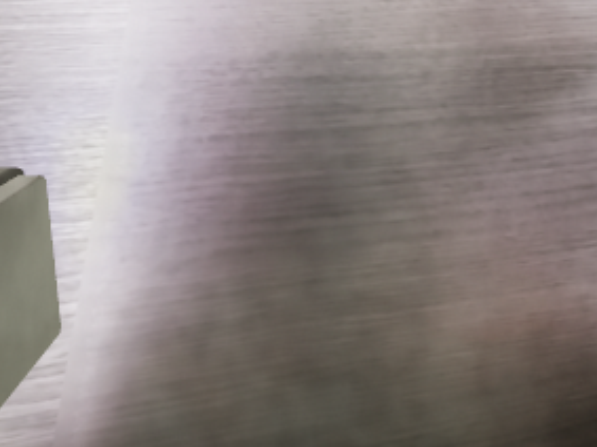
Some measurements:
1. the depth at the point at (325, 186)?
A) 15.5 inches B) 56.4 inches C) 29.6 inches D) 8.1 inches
A
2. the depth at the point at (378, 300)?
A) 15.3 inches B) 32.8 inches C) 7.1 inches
A
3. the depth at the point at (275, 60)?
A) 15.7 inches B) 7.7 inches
A
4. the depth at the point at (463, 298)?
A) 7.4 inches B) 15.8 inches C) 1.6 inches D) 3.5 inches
B
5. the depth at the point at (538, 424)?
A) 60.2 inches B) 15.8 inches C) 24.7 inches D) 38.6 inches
B
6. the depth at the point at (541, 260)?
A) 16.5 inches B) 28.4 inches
A
